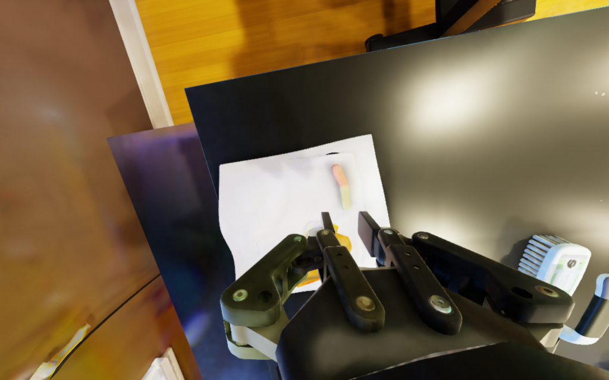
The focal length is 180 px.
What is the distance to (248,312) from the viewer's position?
6.7cm

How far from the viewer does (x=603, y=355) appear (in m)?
0.269

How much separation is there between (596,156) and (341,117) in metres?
0.277

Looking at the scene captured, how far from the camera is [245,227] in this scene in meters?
0.232

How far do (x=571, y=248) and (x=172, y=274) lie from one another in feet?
2.841

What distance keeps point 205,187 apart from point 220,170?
37.8 cm

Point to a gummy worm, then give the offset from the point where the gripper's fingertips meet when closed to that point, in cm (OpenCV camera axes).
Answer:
(342, 187), offset (0.8, -3.2, 4.2)

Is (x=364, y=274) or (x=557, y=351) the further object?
(x=557, y=351)

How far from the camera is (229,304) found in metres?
0.069

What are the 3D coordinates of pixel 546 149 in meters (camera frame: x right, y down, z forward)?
(0.261, -0.044, 0.199)

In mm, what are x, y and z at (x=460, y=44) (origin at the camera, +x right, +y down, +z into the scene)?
(150, -140, 178)

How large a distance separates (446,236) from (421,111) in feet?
0.505

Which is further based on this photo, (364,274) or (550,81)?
(550,81)

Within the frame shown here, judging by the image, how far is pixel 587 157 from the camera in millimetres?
199

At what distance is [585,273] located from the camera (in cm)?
23.6

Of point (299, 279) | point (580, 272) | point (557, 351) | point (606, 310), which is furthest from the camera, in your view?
point (557, 351)

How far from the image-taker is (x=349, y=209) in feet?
0.722

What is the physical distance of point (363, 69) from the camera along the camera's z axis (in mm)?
187
